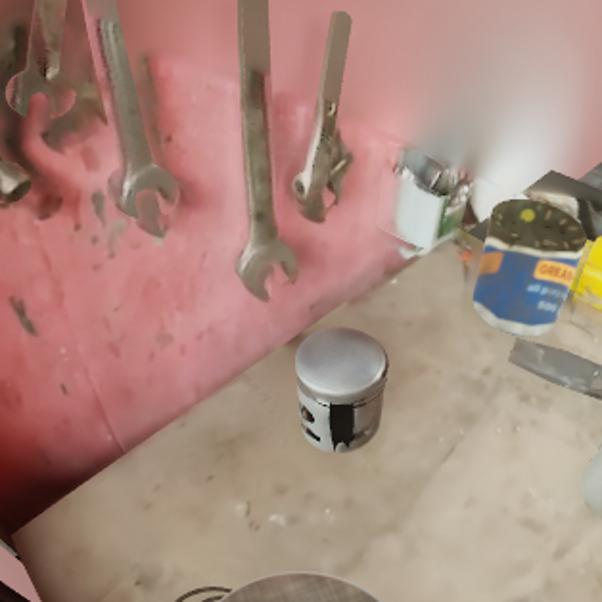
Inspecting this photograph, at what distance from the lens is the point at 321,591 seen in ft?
0.340

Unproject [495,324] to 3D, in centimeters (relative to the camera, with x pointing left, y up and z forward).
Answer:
(-17.3, -2.0, 41.1)

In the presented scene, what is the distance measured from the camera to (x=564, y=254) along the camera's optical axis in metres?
0.344

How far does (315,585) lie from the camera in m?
0.105

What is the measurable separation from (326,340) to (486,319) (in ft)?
0.600

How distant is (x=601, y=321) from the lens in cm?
40.4

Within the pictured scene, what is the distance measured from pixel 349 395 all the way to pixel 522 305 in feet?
0.631

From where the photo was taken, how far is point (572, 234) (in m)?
0.389

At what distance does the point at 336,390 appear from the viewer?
288 mm

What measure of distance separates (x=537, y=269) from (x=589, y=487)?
0.570ft

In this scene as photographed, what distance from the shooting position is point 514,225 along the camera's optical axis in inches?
16.22

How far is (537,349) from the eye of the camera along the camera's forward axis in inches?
13.93

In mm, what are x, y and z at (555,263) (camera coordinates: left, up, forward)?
(-200, 32, 350)

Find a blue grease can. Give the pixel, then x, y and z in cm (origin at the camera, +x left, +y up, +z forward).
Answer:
[541, 273], at (-19.1, 2.4, 35.8)
